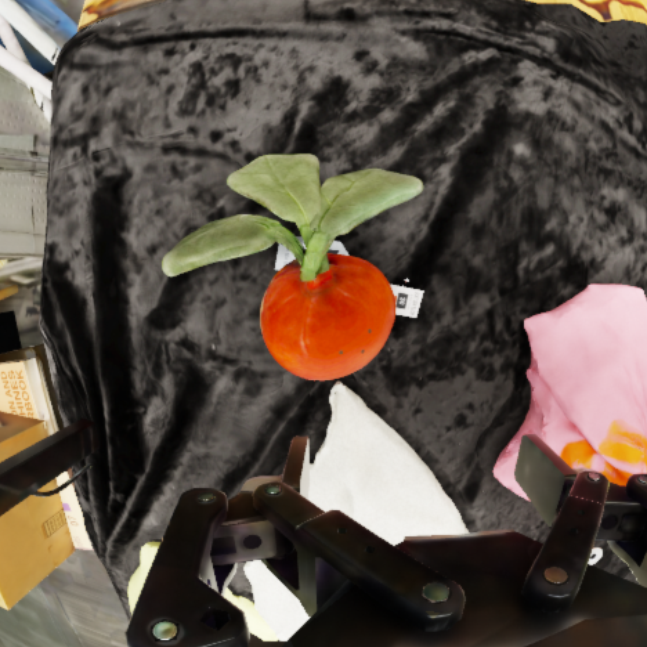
1. I want to know how far the long white tube seen at [3, 54] is from the vegetable plushy seen at [336, 338].
0.883 meters.
2. How far away does the long white tube seen at [3, 54] sit from the point where this was shot?
0.494 meters.
3. When you look at this photo, can you tell me which of the two, the vegetable plushy seen at [336, 338] or point [467, 575], is positioned farther away from the camera that took it?
The vegetable plushy seen at [336, 338].
4. Depth to point [158, 62], please.
0.271 meters.
5. How far is point [375, 252] from point [158, 62]?
0.243 meters.
6. I'd like the distance from the camera to point [527, 344].
0.271 meters.
7. quick q: point [351, 29] under 0.2 meters from the cam?
No.
